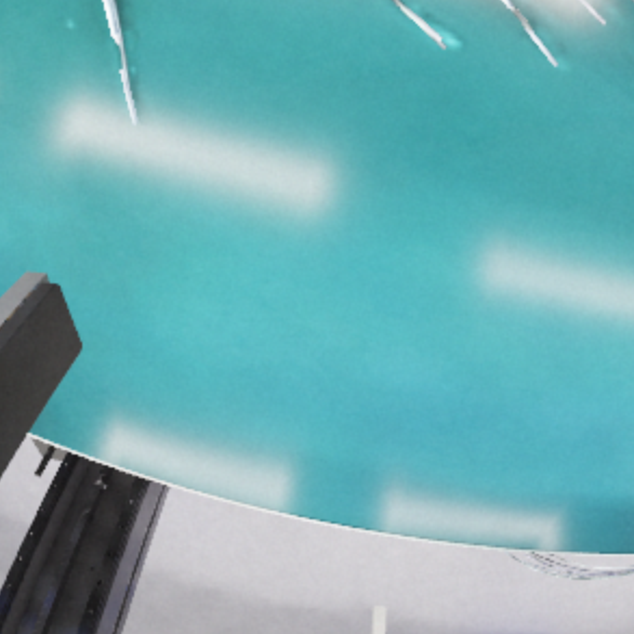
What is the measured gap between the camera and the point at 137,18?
15.7 cm

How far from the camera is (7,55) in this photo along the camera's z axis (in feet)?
0.560

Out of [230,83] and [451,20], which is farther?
[230,83]

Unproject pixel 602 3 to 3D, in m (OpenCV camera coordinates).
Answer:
(0.076, -0.083, 0.131)

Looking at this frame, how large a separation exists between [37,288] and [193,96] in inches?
4.21

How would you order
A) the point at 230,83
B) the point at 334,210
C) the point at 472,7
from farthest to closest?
the point at 334,210, the point at 230,83, the point at 472,7

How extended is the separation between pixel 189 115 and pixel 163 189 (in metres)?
0.028

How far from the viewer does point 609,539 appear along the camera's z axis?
0.287 meters

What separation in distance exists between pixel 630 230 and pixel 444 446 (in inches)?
4.77

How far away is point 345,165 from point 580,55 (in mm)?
77

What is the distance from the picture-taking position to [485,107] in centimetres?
15.7

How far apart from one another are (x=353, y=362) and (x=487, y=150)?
0.095 meters

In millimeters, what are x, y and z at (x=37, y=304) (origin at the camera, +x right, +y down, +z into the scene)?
(-39, 0, 79)

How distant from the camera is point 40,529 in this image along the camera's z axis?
70.2 cm

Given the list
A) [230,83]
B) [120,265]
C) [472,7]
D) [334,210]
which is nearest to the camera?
[472,7]

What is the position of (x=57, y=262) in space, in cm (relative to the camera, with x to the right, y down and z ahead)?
(-10.2, -1.7, 22.0)

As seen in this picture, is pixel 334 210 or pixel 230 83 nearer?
pixel 230 83

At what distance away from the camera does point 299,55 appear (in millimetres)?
156

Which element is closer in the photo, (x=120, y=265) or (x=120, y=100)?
(x=120, y=100)

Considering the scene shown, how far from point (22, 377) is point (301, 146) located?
0.120 meters

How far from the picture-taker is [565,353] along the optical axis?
0.208m

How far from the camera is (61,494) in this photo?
2.472 feet

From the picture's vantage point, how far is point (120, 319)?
0.231 metres
